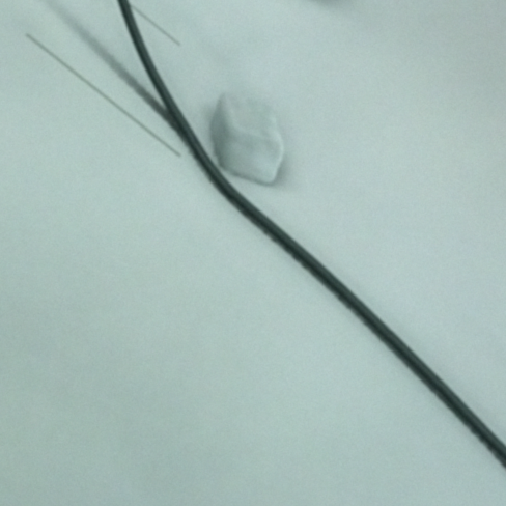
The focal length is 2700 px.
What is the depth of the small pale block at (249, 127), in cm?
159.9
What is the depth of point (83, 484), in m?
1.374
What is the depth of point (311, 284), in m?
1.481
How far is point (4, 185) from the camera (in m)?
1.502
